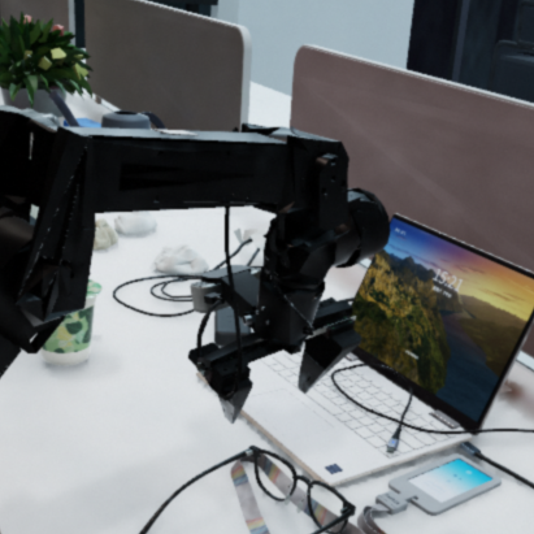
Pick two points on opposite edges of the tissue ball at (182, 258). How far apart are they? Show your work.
Real span ≈ 8.2 cm
Endpoints: (156, 257), (204, 260)
Span in pixels = √((204 − 156)² + (260 − 257)²) = 48 px
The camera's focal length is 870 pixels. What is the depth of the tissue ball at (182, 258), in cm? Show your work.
Depth = focal length × real span / span in pixels = 870 × 8.2 / 48 = 148.6 cm
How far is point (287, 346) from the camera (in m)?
0.780
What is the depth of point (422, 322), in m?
1.108
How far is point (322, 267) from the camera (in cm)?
73.2
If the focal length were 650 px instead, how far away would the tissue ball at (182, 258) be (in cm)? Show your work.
Depth = focal length × real span / span in pixels = 650 × 8.2 / 48 = 111.0 cm
